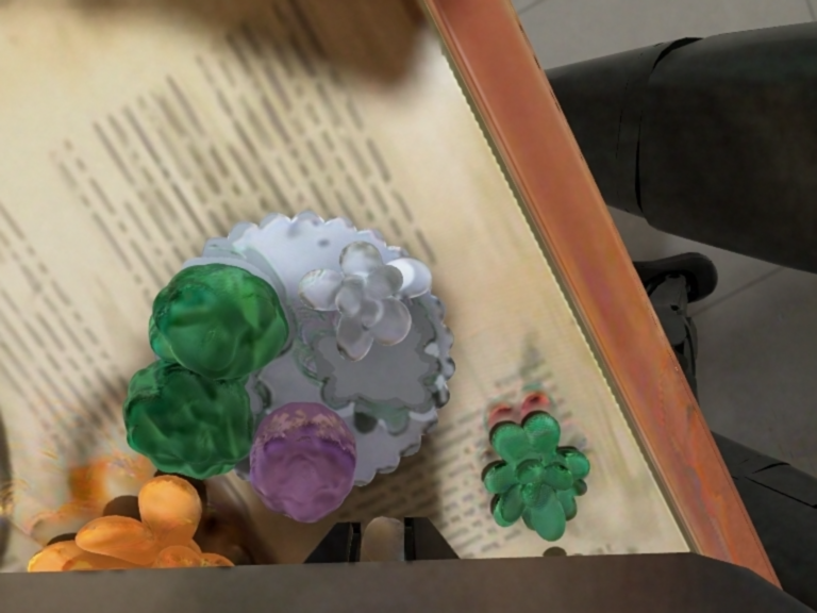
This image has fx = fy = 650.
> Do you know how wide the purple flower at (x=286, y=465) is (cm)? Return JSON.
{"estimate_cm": 2.4}
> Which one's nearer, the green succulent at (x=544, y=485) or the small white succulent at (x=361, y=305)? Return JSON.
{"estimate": "small white succulent"}
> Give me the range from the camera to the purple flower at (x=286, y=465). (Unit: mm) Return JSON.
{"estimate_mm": 143}
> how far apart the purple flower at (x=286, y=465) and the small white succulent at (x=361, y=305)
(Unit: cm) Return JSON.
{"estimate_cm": 3.9}
